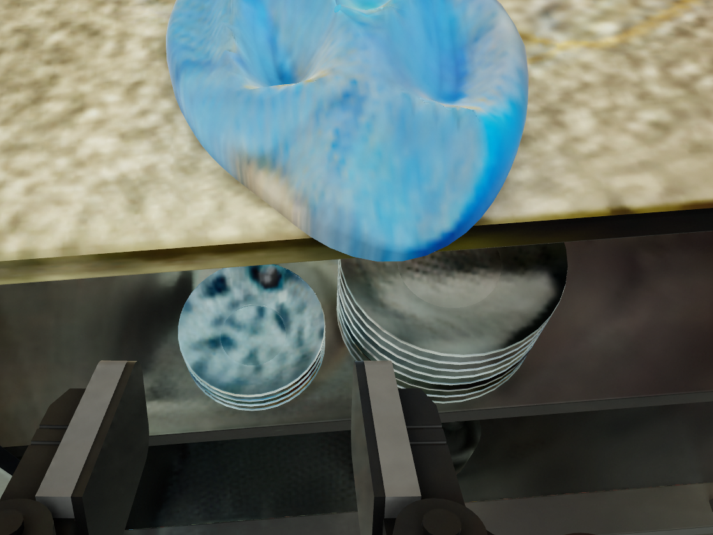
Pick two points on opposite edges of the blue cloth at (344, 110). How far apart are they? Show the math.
Physical size: about 10.5 cm
Opposite edges: (180, 110), (527, 110)
Size in pixels = 527 - 180 = 347 px
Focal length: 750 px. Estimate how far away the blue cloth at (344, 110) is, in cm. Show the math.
Distance from the camera = focal length * physical size / size in pixels = 750 * 10.5 / 347 = 22.7 cm
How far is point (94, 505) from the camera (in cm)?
11.0
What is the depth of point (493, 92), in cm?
22.4
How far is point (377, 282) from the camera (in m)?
0.564
